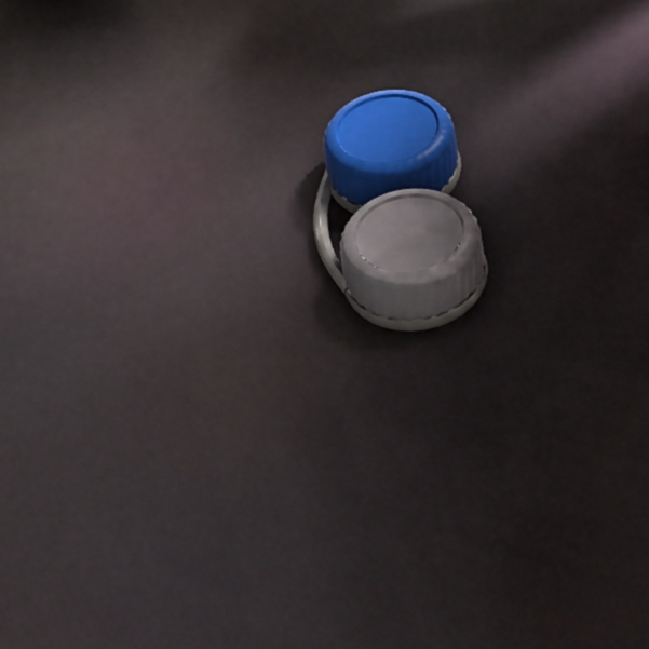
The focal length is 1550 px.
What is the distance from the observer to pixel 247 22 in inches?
15.78

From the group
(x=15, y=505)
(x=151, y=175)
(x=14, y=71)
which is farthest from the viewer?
(x=14, y=71)

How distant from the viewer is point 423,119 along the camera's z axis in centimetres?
34.3

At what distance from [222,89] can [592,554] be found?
0.535 ft

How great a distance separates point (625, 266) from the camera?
1.061ft

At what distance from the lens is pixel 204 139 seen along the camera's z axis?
371mm

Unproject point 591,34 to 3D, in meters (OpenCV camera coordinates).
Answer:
(0.065, -0.071, 0.377)

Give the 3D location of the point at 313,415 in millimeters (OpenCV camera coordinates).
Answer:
(-2, 18, 309)

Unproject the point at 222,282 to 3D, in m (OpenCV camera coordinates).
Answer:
(-0.022, -0.009, 0.338)

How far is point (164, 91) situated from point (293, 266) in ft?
0.244

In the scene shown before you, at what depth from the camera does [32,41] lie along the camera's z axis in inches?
16.09

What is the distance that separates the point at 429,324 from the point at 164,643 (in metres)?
0.086

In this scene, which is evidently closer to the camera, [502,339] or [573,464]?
[573,464]

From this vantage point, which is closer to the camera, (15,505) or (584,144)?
(15,505)

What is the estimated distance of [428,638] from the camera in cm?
27.1

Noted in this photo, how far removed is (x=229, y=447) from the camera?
0.306m

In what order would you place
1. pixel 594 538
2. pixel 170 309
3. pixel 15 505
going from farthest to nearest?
pixel 170 309 → pixel 15 505 → pixel 594 538

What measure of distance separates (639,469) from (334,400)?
0.204ft

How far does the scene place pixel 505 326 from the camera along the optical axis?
317 mm

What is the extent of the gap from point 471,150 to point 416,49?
4.1 centimetres

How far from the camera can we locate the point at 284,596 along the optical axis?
0.921 ft

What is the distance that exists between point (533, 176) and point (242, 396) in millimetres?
86

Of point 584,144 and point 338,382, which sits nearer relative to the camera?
point 338,382
